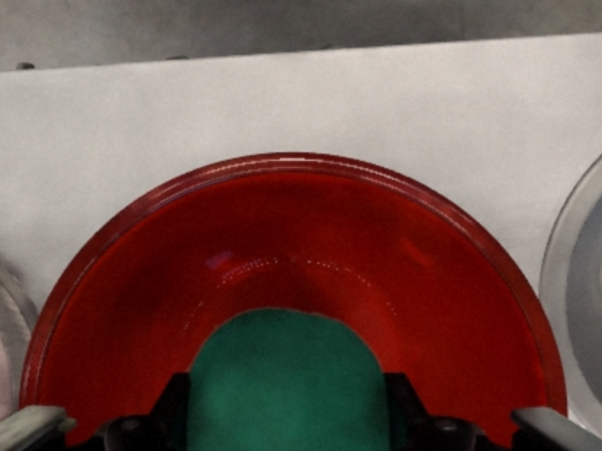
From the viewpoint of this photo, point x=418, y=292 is 206 mm away.
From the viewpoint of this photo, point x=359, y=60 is 238 mm away.
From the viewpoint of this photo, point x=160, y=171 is 240 mm away.
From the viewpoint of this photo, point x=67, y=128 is 238 mm away.
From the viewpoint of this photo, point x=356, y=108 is 239 mm away.
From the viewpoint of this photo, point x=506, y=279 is 167 mm away.
